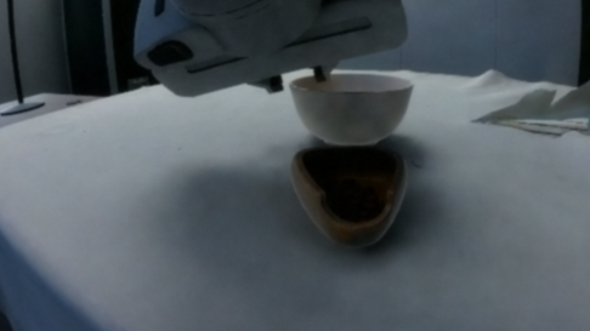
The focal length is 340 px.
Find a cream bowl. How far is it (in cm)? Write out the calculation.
Location: (329, 108)
Opposite edges: (295, 109), (407, 109)
Size in pixels = 407 - 295 = 112 px
True size ~ 9.9 cm
Depth = focal length * true size / size in pixels = 340 * 9.9 / 112 = 30.1 cm
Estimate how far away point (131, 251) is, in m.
0.167
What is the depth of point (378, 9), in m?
0.210
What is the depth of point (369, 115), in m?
0.270
